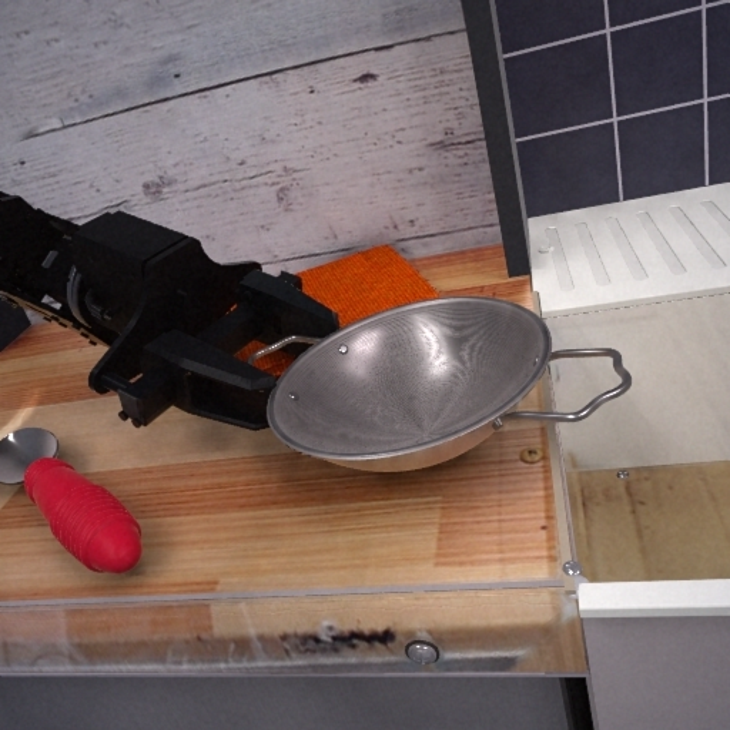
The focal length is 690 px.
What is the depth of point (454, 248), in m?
0.407
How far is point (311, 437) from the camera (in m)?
0.244
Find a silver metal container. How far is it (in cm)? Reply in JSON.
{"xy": [444, 354], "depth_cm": 27.5}
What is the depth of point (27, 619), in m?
0.233
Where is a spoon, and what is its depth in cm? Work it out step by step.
Location: (66, 504)
Edges: (48, 522), (91, 480)
Size in the image = √((91 - 48)² + (522 - 480)²) = 60 px
True size ≈ 2.1 cm
Distance from the camera = focal length · true size / size in the image = 690 · 2.1 / 60 = 24.1 cm
